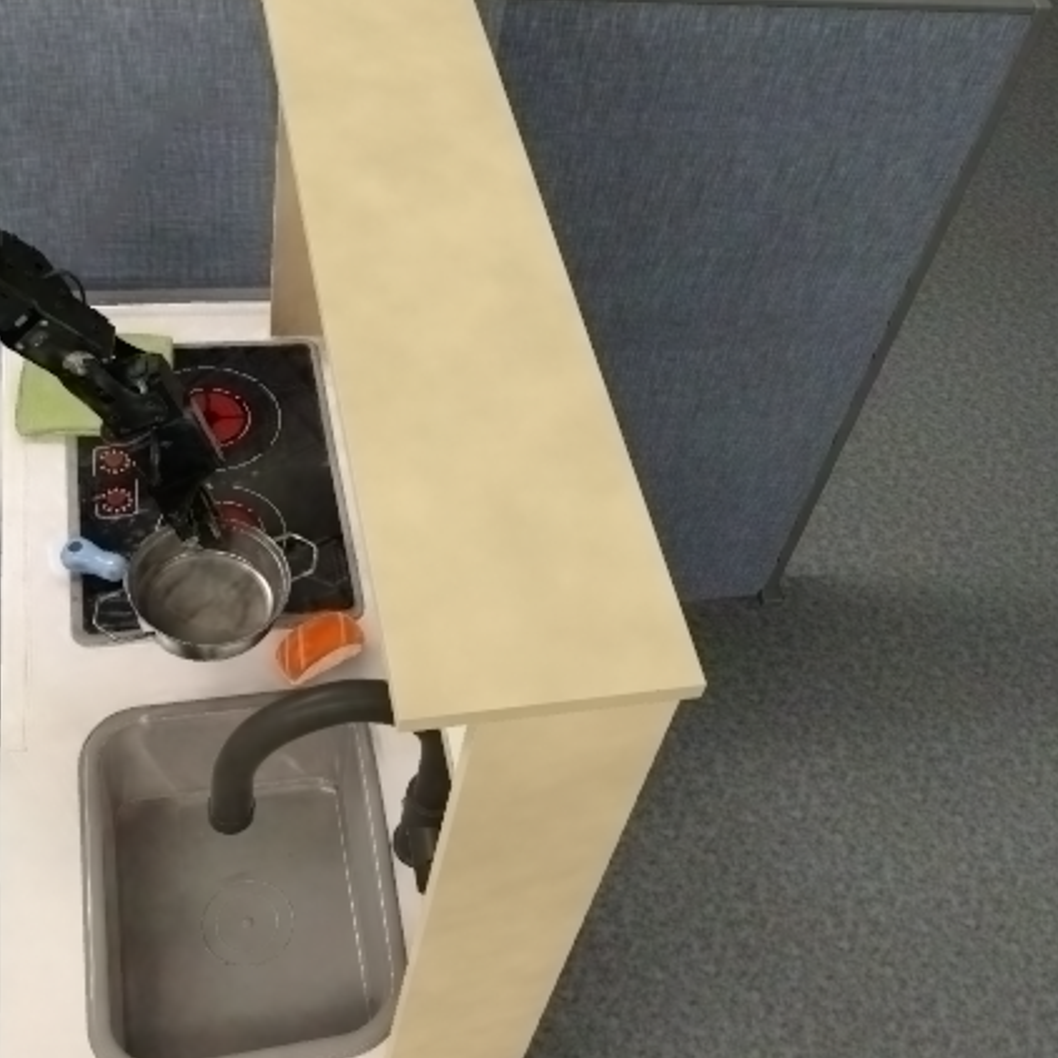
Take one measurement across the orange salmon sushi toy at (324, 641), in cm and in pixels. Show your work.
True span ≈ 5.9 cm
Opposite edges: (278, 665), (358, 625)
Span in pixels = sqrt((358 - 278)^2 + (665 - 625)^2) = 89 px
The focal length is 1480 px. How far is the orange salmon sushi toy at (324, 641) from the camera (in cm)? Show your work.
Distance = focal length * true span / span in pixels = 1480 * 5.9 / 89 = 98.1 cm
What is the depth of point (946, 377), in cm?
231.4
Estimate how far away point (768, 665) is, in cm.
187.9
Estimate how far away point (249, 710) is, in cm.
97.8
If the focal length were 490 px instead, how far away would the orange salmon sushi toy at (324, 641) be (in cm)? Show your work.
Distance = focal length * true span / span in pixels = 490 * 5.9 / 89 = 32.5 cm
